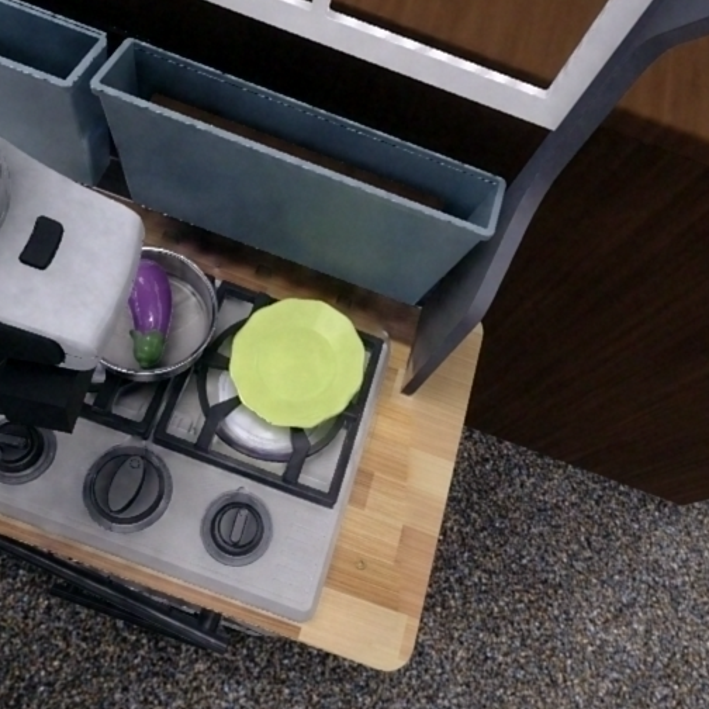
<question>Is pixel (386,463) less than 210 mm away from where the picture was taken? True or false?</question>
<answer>false</answer>
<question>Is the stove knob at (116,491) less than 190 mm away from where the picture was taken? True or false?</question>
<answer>false</answer>
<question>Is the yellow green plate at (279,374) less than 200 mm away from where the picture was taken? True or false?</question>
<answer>false</answer>
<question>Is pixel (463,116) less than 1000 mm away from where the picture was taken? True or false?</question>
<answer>true</answer>
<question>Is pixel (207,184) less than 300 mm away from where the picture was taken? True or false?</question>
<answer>false</answer>
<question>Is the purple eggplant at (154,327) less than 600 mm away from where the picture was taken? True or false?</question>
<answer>true</answer>
